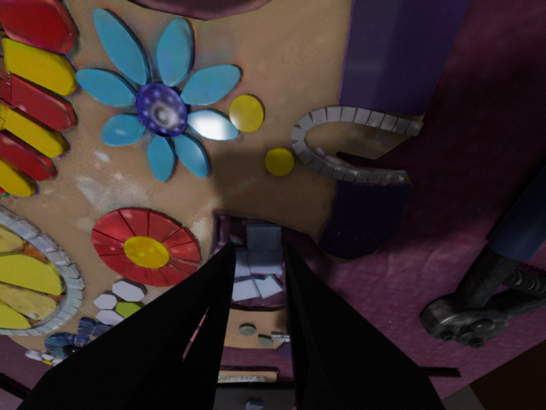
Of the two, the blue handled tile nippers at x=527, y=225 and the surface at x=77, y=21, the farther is the blue handled tile nippers at x=527, y=225.
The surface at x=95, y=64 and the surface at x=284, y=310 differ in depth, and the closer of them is the surface at x=95, y=64.
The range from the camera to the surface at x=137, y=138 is nine centimetres.
